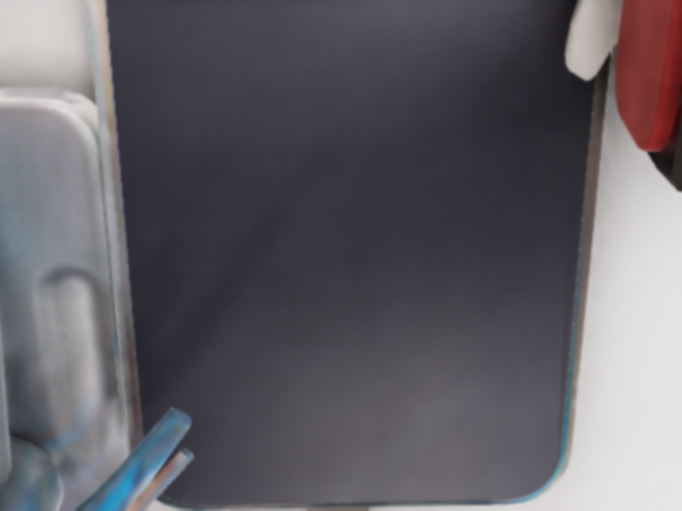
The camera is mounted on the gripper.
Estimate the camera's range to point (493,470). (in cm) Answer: 20.5
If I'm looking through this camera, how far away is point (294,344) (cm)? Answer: 19.2
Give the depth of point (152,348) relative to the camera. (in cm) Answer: 19.1
